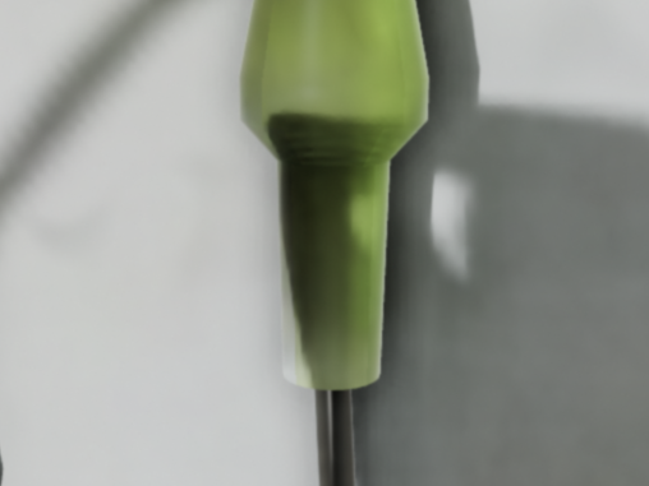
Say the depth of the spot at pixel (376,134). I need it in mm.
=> 128 millimetres
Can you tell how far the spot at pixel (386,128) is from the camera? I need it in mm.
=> 128 millimetres
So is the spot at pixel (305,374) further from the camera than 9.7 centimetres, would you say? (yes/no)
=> yes
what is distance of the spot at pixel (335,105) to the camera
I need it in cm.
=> 12.5 centimetres
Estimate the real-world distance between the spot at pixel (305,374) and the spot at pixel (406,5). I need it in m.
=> 0.046 metres
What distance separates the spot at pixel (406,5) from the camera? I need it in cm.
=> 12.9 centimetres
